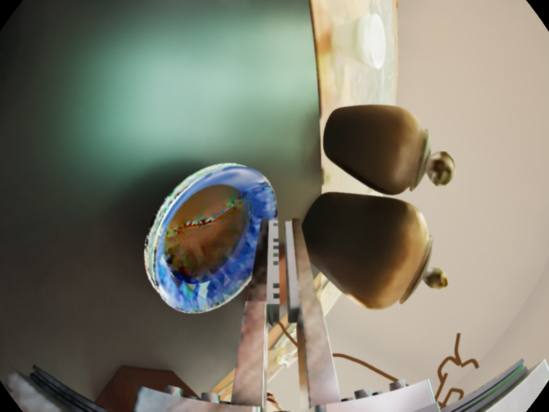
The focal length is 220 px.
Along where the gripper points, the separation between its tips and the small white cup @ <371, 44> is 15.2 cm.
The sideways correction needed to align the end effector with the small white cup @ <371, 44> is 9.5 cm to the right.
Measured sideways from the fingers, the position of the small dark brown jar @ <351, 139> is 6.7 cm to the right.
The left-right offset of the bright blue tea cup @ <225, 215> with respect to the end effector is 3.0 cm to the left.
